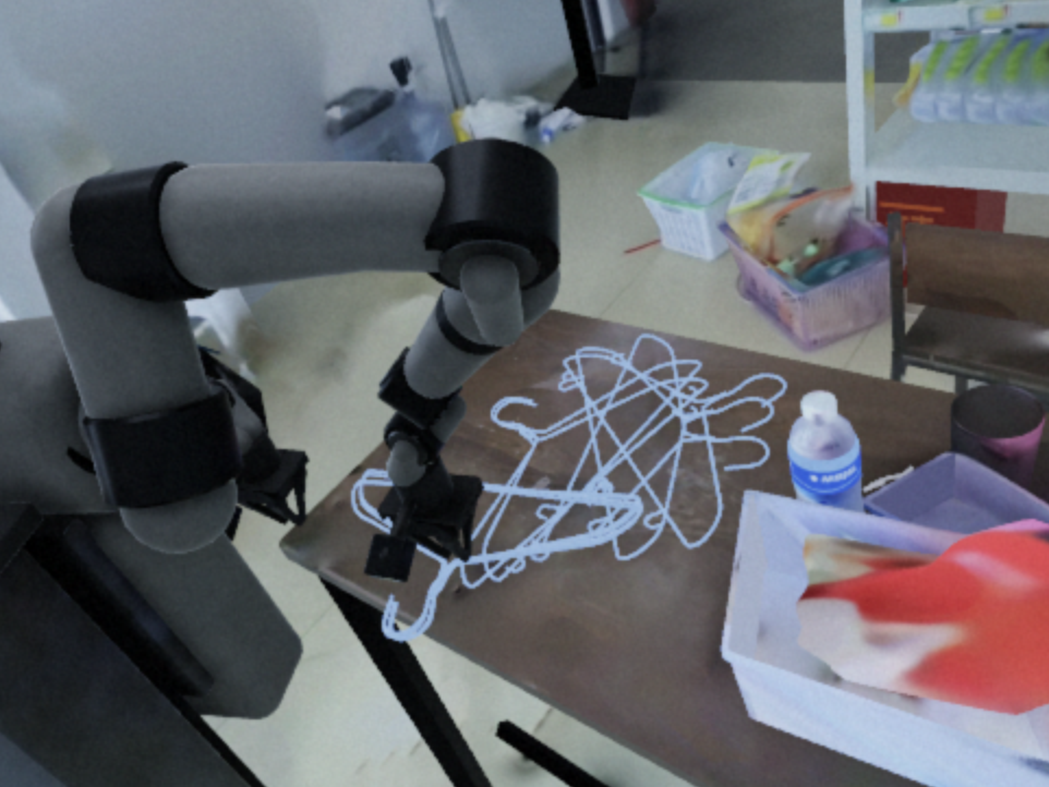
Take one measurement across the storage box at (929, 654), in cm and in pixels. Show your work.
Real span ≈ 22.2 cm
Endpoints: (886, 769), (976, 532)
Span in the image = √((976 - 886)² + (769 - 532)²) = 254 px
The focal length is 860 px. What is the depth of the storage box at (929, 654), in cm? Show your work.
Distance from the camera = focal length × real span / span in the image = 860 × 22.2 / 254 = 75.2 cm
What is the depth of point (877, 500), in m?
0.922
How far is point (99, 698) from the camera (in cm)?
66.4
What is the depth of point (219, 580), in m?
0.750
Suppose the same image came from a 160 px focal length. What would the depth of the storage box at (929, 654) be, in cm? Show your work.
Distance from the camera = focal length × real span / span in the image = 160 × 22.2 / 254 = 14.0 cm
